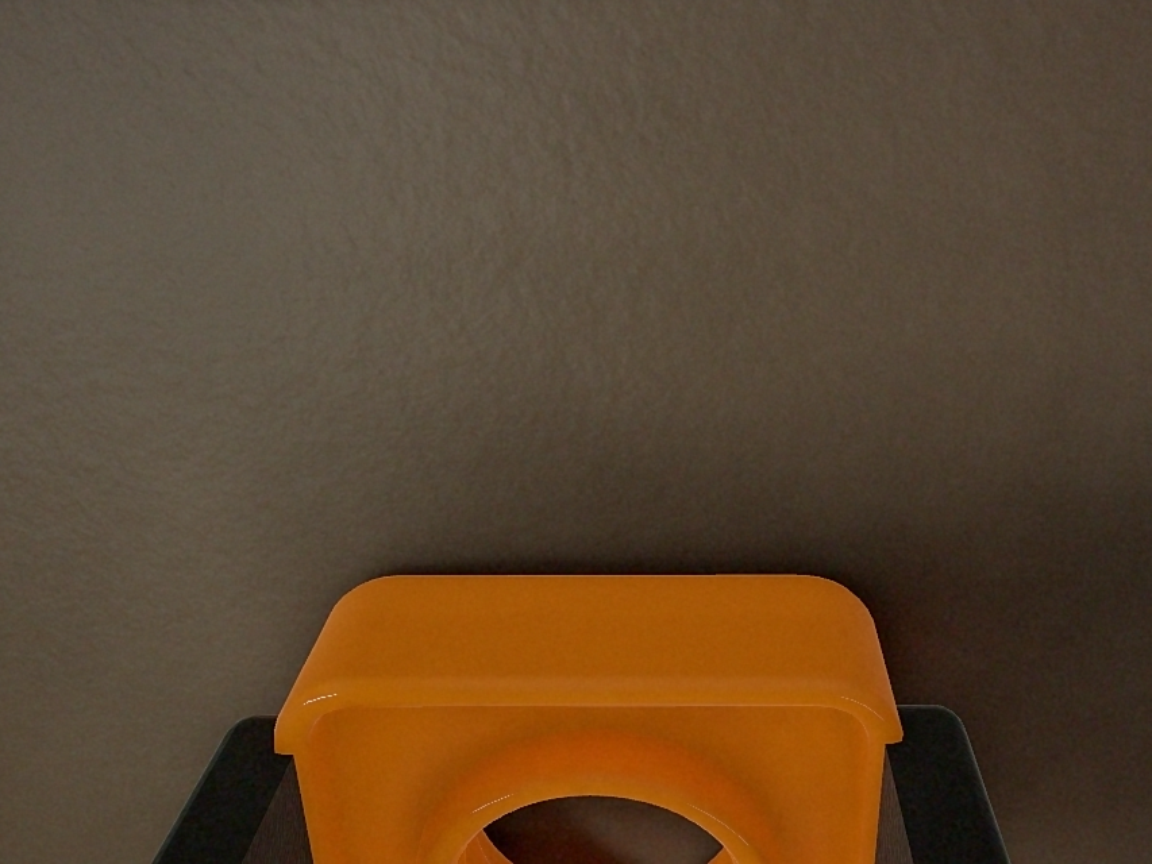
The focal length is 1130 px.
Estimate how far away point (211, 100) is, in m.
0.074
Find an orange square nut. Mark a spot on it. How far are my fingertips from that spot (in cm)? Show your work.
Where the fingertips would meet: pixel (601, 788), depth ≈ 8.9 cm
Orange square nut: pixel (756, 753), depth ≈ 8.3 cm
Ahead = object depth − fingertip depth = 8.3 − 8.9 = -0.6 cm
Right of the fingertips ≈ 1.2 cm
Down from the fingertips ≈ -0.4 cm
Total distance = √(ahead² + right² + down²) = √((-0.6)² + 1.2² + (-0.4)²) = 1.4 cm
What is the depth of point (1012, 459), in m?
0.084
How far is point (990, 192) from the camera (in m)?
0.076
